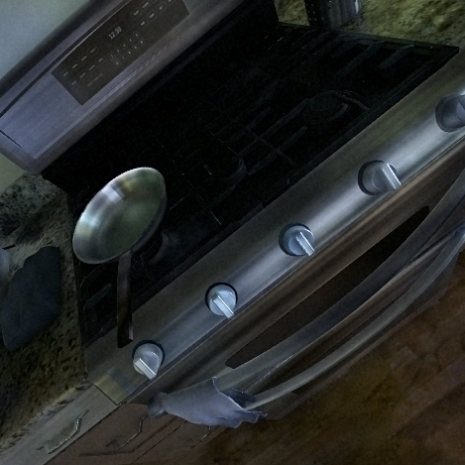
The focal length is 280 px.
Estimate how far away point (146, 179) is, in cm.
56.7
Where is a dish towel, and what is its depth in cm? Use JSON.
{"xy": [195, 401], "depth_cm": 44.3}
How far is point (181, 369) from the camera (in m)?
0.474
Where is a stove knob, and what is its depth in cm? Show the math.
Location: (298, 243)
Endpoints: (282, 241), (314, 241)
Size in the image = 314 − 282 = 32 px
Actual size ≈ 4.3 cm
Distance = focal length × actual size ÷ size in the image = 280 × 4.3 ÷ 32 = 37.6 cm
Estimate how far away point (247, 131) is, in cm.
54.8
